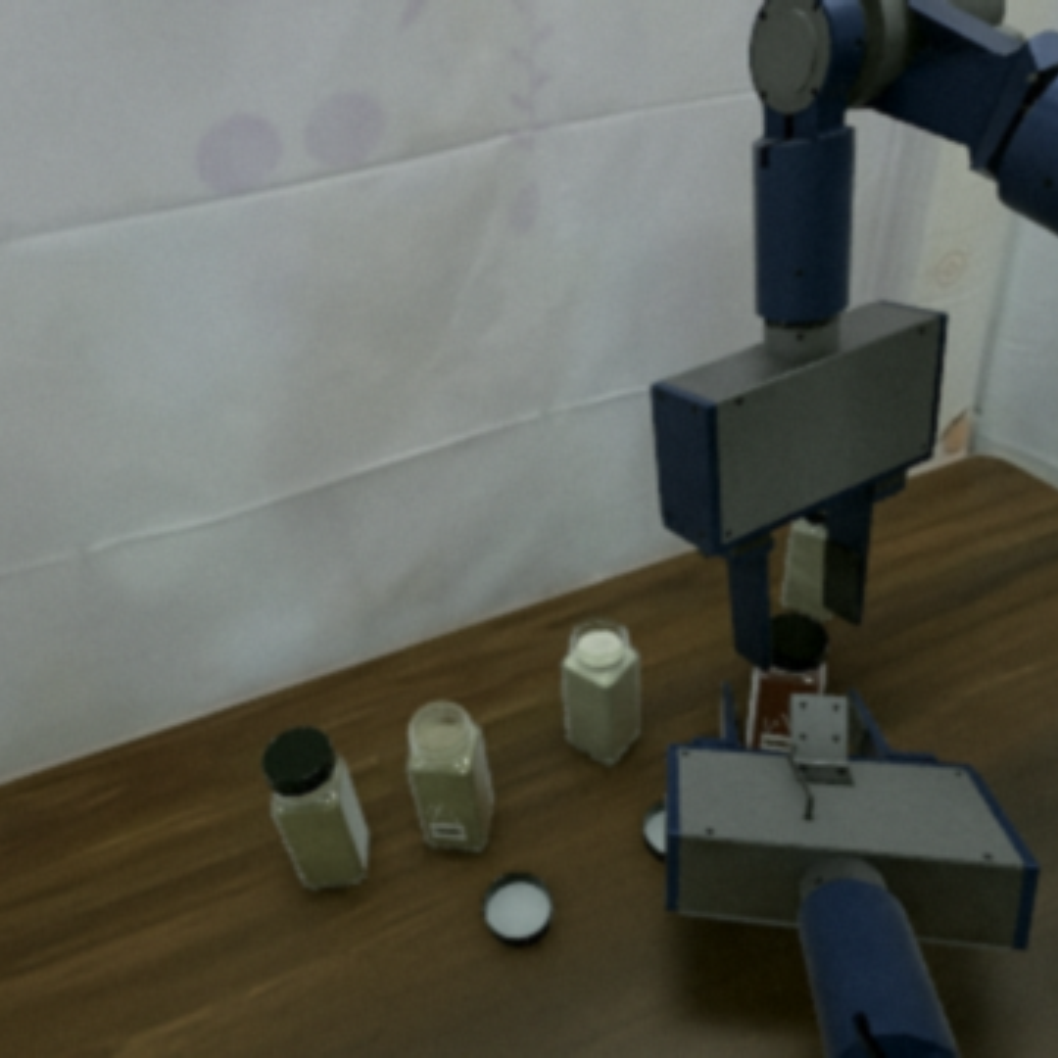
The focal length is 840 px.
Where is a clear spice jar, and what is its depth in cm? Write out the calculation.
Pixel: (336, 827)
Opposite edges: (285, 846), (361, 813)
Span in the image = sqrt((361 - 285)^2 + (846 - 813)^2) = 83 px
Real span ≈ 5.0 cm
Depth = focal length * real span / span in the image = 840 * 5.0 / 83 = 50.6 cm
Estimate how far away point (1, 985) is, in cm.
50.3
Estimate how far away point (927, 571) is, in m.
0.69
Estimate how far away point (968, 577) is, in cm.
68.1
